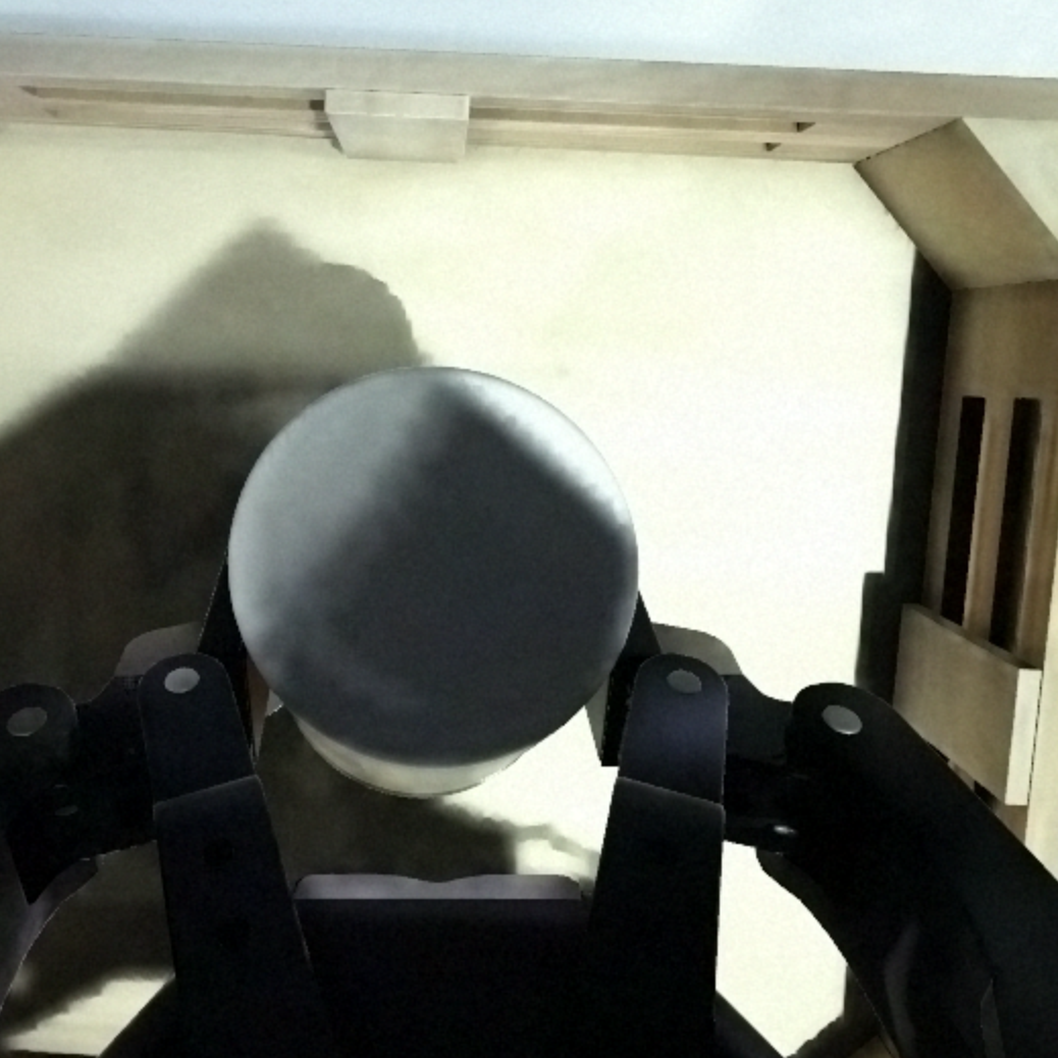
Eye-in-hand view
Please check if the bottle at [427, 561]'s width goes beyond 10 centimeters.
No
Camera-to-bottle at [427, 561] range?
Roughly 11.9 centimeters
